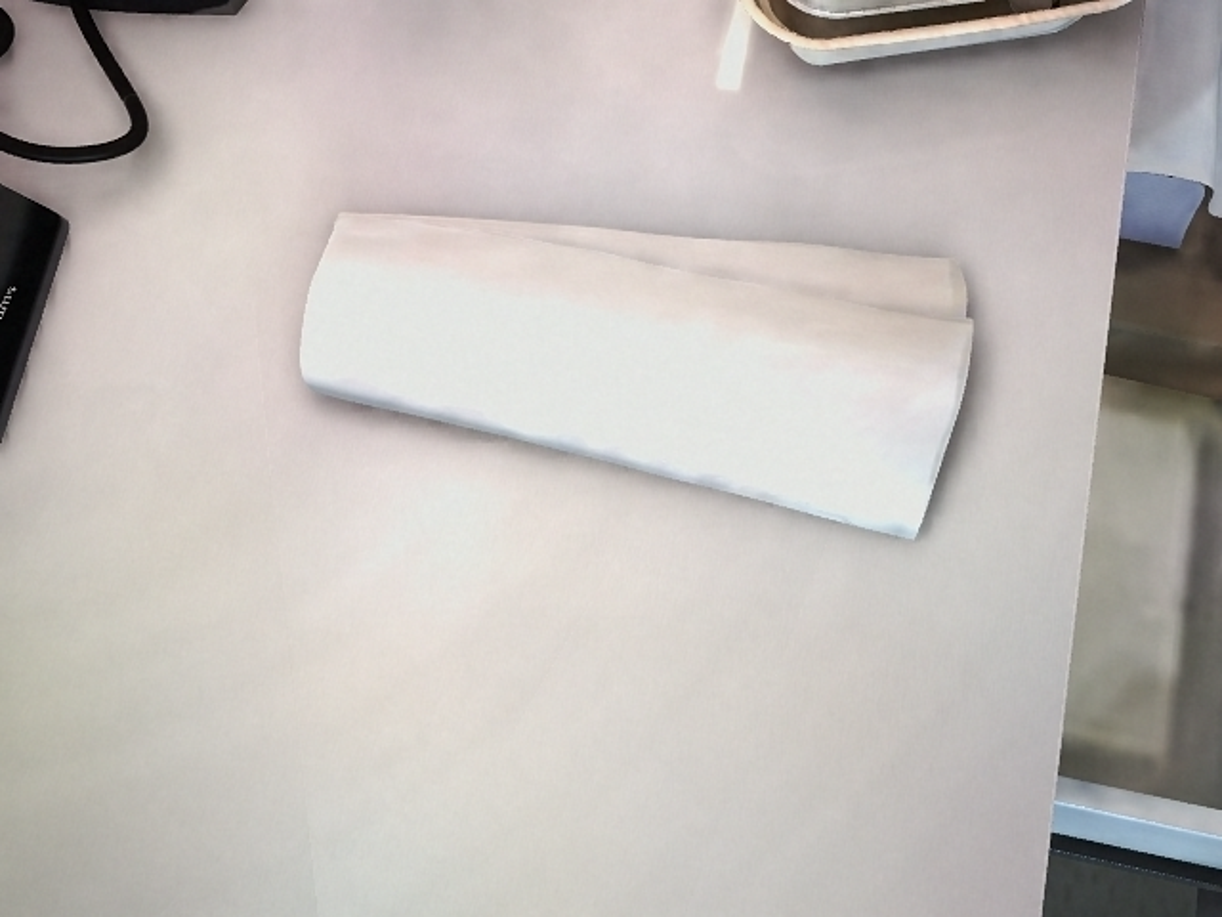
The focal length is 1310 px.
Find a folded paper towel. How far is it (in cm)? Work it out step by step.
Location: (617, 327)
Endpoints: (324, 248), (960, 405)
Size in pixels = √((960 - 324)² + (405 - 248)²) = 655 px
True size ≈ 23.8 cm
Distance from the camera = focal length · true size / size in pixels = 1310 · 23.8 / 655 = 47.6 cm
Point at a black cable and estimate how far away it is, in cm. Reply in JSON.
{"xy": [142, 125], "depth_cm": 50.5}
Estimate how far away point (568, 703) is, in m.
0.453
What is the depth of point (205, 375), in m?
0.495
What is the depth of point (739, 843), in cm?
43.6
